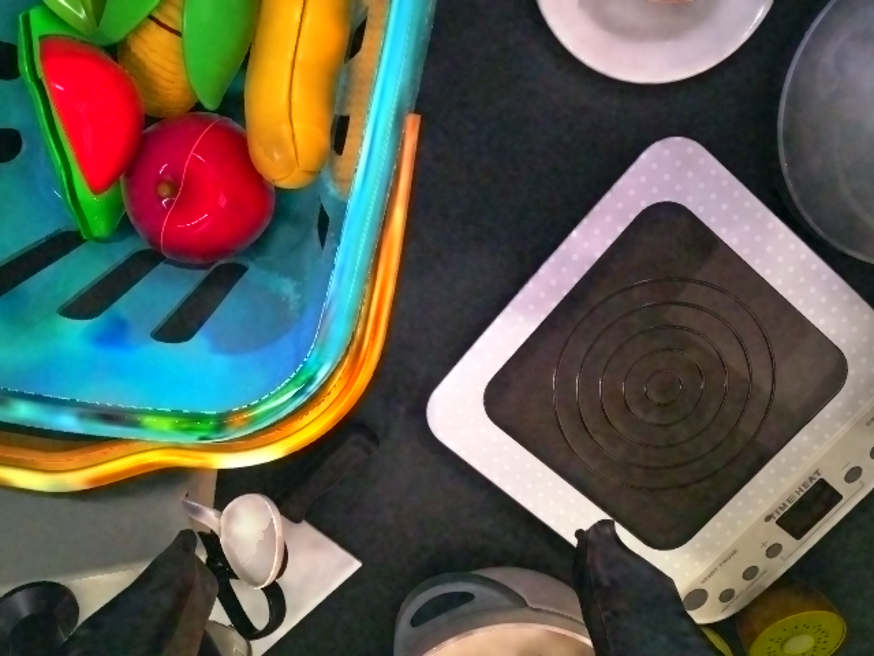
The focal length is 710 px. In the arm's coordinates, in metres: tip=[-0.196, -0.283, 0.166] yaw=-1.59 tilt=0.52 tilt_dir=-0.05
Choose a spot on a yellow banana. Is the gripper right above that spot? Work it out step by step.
Yellow banana: at (291, 100)
Going straight down, the gripper lands at: (412, 300)
Offset right in the image ≈ -0.042 m
Offset up in the image ≈ 0.081 m
Image right, in the arm's axes = (cos(yaw), sin(yaw)) = (cos(-1.59), sin(-1.59)) = (-0.019, -1.000)
Image up, in the arm's axes = (-sin(yaw), cos(yaw)) = (1.000, -0.019)
Move = offset right * image right + offset up * image up = -0.042 * (-0.019, -1.000) + 0.081 * (1.000, -0.019) = (0.082, 0.040) m
Target = tip + move = (-0.196, -0.283) + (0.082, 0.040) = (-0.114, -0.243) m
Length of the move = sqrt(0.082^2 + 0.040^2) = 0.091 m
Lined up (within 0.02 m)? 0.091 >= 0.02, so no
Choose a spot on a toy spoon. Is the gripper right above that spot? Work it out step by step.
Toy spoon: at (250, 535)
Going straight down, the gripper lands at: (412, 300)
Offset right in the image ≈ -0.058 m
Offset up in the image ≈ -0.071 m
Image right, in the arm's axes = (cos(yaw), sin(yaw)) = (cos(-1.59), sin(-1.59)) = (-0.019, -1.000)
Image up, in the arm's axes = (-sin(yaw), cos(yaw)) = (1.000, -0.019)
Move = offset right * image right + offset up * image up = -0.058 * (-0.019, -1.000) + (-0.071) * (1.000, -0.019) = (-0.070, 0.059) m
Target = tip + move = (-0.196, -0.283) + (-0.070, 0.059) = (-0.266, -0.224) m
Length of the move = sqrt((-0.070)^2 + 0.059^2) = 0.092 m
Lined up (within 0.02 m)? 0.092 >= 0.02, so no
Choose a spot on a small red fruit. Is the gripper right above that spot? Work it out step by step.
Small red fruit: at (94, 86)
Going straight down, the gripper lands at: (412, 300)
Offset right in the image ≈ -0.099 m
Offset up in the image ≈ 0.083 m
Image right, in the arm's axes = (cos(yaw), sin(yaw)) = (cos(-1.59), sin(-1.59)) = (-0.019, -1.000)
Image up, in the arm's axes = (-sin(yaw), cos(yaw)) = (1.000, -0.019)
Move = offset right * image right + offset up * image up = -0.099 * (-0.019, -1.000) + 0.083 * (1.000, -0.019) = (0.085, 0.097) m
Target = tip + move = (-0.196, -0.283) + (0.085, 0.097) = (-0.111, -0.186) m
Length of the move = sqrt(0.085^2 + 0.097^2) = 0.129 m
Lined up (within 0.02 m)? 0.129 >= 0.02, so no
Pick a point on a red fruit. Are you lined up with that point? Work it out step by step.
Red fruit: at (163, 142)
Going straight down, the gripper lands at: (412, 300)
Offset right in the image ≈ -0.085 m
Offset up in the image ≈ 0.066 m
Image right, in the arm's axes = (cos(yaw), sin(yaw)) = (cos(-1.59), sin(-1.59)) = (-0.019, -1.000)
Image up, in the arm's axes = (-sin(yaw), cos(yaw)) = (1.000, -0.019)
Move = offset right * image right + offset up * image up = -0.085 * (-0.019, -1.000) + 0.066 * (1.000, -0.019) = (0.068, 0.084) m
Target = tip + move = (-0.196, -0.283) + (0.068, 0.084) = (-0.128, -0.199) m
Length of the move = sqrt(0.068^2 + 0.084^2) = 0.108 m
Lined up (within 0.02 m)? 0.108 >= 0.02, so no
